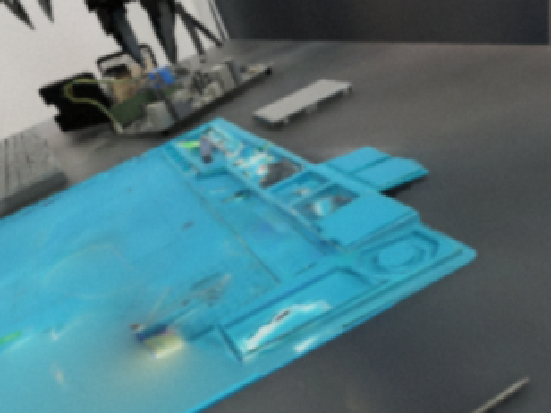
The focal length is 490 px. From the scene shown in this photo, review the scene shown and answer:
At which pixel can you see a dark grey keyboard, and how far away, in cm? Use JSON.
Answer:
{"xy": [16, 161], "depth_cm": 76.1}

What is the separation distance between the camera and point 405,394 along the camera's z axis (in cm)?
19.1

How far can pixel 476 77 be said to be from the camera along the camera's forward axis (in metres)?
0.489

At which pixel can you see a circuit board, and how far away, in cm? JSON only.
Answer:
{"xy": [133, 117], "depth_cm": 79.0}

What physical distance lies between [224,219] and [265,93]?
362 mm

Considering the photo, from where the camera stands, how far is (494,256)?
0.822 feet

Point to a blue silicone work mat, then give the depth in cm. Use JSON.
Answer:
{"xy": [217, 260], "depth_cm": 33.5}

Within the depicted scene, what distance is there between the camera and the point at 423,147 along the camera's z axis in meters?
0.393

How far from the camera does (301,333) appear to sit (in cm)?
23.7

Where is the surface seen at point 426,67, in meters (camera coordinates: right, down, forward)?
(0.164, -0.145, 0.570)

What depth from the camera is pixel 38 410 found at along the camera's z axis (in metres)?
0.251

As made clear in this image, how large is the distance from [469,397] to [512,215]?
0.131m

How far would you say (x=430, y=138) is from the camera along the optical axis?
1.322 ft

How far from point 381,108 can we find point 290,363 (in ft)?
1.100

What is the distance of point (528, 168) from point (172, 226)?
0.263m

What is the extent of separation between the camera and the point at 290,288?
27.1 cm

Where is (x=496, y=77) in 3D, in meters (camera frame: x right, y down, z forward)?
(0.199, -0.111, 0.472)
